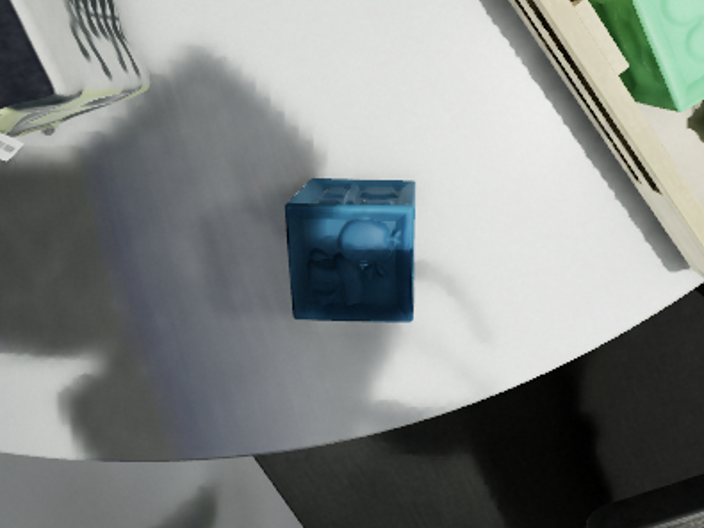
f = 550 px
Is the spot at (95,156) nearer the camera than the green block at (685,50), or is it the reverse? -> green block at (685,50)
Where along the depth axis is the blue block at (330,236), counting from the camera, in inches? A rough figure will do. Just the number. -> 9
Give me the range from the camera to the spot at (352,257). Report lengths in inches. A rough figure will do. Just the number. -> 9
How far away does the spot at (398,486) sit from the point where this was shot, in inches? A rough figure will do. Just the number. -> 49
Is the spot at (207,516) in excess of 100 inches from the lens? Yes or no? -> No.
Tell me which of the spot at (29,2) and the spot at (507,516) is more distant from the lens. -> spot at (507,516)
